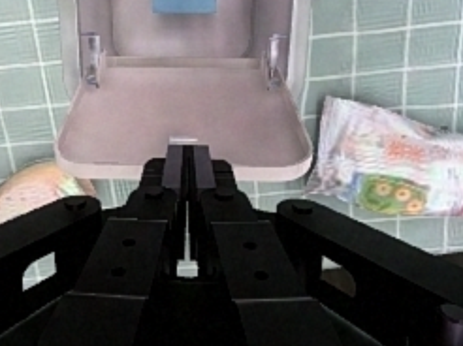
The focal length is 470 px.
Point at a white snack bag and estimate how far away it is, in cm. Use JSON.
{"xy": [433, 160], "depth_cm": 42.4}
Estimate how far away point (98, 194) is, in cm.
48.3
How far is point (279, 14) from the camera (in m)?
0.332
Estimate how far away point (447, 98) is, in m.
0.448
